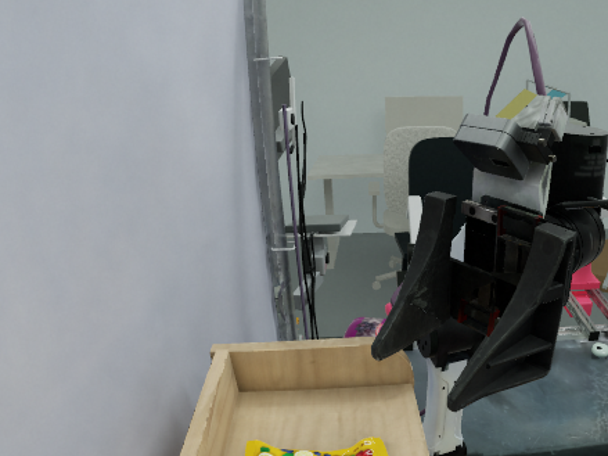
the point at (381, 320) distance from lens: 124.4 centimetres
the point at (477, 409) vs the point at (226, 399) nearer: The point at (226, 399)
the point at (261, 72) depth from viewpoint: 80.8 centimetres
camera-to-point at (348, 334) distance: 120.1 centimetres
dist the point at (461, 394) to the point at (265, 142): 66.5 centimetres
